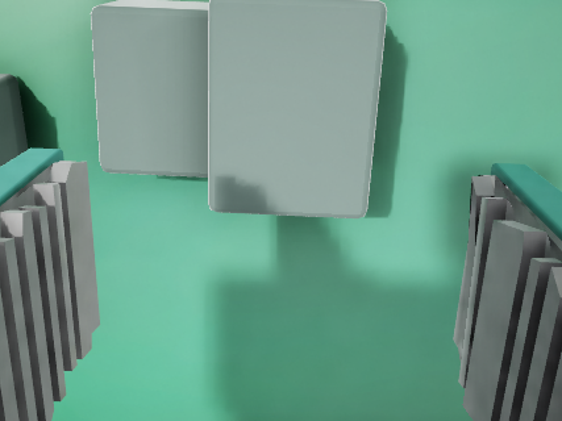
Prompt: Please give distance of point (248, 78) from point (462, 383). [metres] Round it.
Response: 0.08

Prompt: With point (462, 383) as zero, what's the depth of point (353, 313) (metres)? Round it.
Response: 0.12

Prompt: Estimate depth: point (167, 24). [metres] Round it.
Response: 0.14

